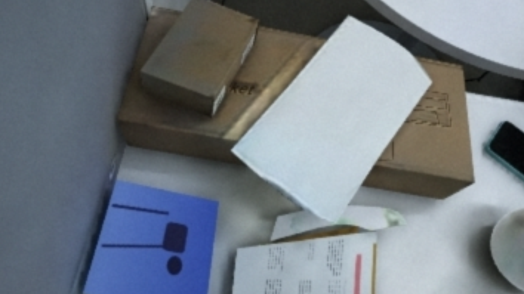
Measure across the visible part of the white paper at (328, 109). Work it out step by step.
Actual span ≈ 14.2 cm
Opposite edges: (293, 81), (381, 152)
Span in pixels = √((381 − 293)² + (152 − 81)²) = 113 px
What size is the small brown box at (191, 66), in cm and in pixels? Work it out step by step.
Actual span ≈ 13.8 cm
Opposite edges: (170, 103), (226, 7)
Span in pixels = √((226 − 170)² + (103 − 7)²) = 111 px
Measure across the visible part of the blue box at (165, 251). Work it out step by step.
Actual span ≈ 12.7 cm
Opposite edges: (99, 238), (211, 260)
Span in pixels = √((211 − 99)² + (260 − 238)²) = 114 px
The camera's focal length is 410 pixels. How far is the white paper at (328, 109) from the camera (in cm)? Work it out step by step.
Distance from the camera = focal length × actual span / span in pixels = 410 × 14.2 / 113 = 51.5 cm
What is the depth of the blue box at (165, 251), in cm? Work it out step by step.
Distance from the camera = focal length × actual span / span in pixels = 410 × 12.7 / 114 = 45.7 cm
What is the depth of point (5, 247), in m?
0.284
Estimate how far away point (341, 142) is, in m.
0.490
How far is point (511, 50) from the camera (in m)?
0.723
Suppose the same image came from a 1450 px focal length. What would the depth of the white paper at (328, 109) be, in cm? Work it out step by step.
Distance from the camera = focal length × actual span / span in pixels = 1450 × 14.2 / 113 = 182.2 cm
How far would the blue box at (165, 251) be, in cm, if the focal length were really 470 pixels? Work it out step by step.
Distance from the camera = focal length × actual span / span in pixels = 470 × 12.7 / 114 = 52.4 cm
